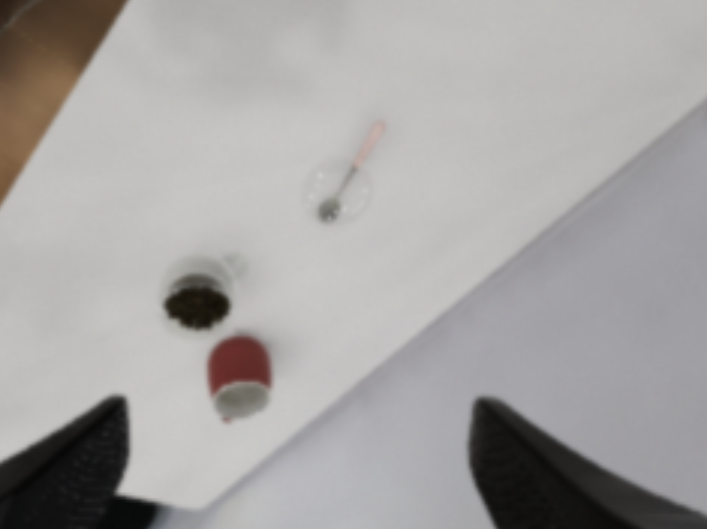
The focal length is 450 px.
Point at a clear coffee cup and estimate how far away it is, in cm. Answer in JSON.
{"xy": [224, 278], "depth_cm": 51.5}
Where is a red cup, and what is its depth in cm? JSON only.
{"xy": [245, 377], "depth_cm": 58.9}
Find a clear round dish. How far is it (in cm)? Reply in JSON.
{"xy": [359, 202], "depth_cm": 55.9}
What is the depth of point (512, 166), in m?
0.576
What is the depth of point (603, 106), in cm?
54.9
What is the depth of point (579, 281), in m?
0.593
